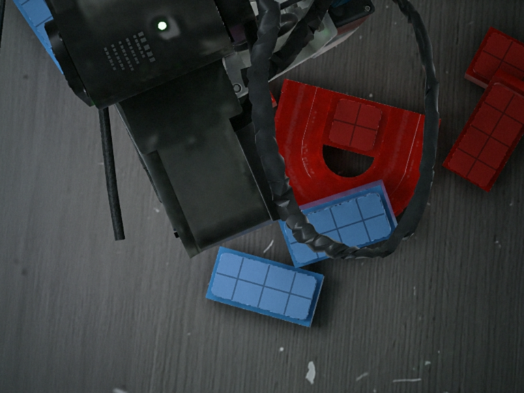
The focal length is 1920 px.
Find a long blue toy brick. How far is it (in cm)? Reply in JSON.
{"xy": [262, 293], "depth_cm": 112.8}
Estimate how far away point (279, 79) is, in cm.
116.3
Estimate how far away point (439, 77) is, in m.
1.157
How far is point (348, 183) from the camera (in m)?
1.145
